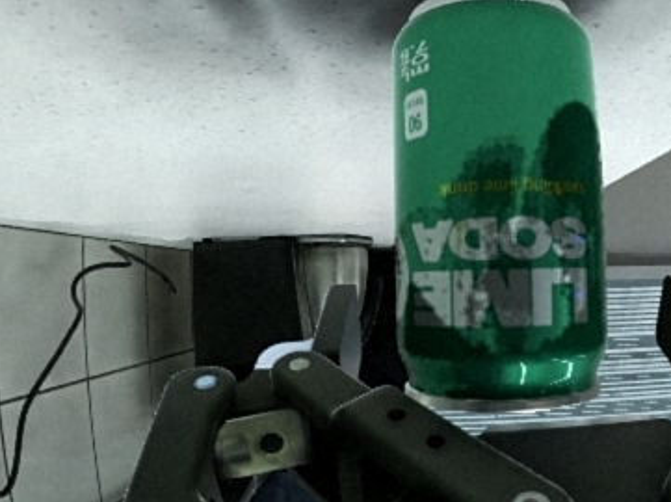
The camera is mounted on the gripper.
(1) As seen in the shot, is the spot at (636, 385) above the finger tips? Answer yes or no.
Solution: No
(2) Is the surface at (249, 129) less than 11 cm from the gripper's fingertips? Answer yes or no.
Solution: No
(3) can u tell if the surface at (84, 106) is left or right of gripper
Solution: Left
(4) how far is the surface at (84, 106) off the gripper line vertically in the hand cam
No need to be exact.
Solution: 5 cm up
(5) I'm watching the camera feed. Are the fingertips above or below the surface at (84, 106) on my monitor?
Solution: Below
